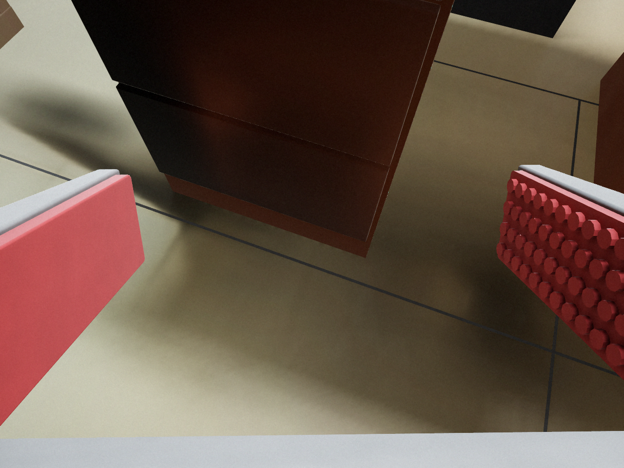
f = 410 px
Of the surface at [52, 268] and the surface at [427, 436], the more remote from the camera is the surface at [52, 268].
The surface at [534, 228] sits 0.081 m from the camera.
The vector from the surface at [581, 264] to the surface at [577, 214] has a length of 0.008 m.
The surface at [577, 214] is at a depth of 0.068 m.
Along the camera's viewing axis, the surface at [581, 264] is 0.067 m out.
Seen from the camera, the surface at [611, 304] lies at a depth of 0.061 m.
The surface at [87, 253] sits 0.074 m from the camera.
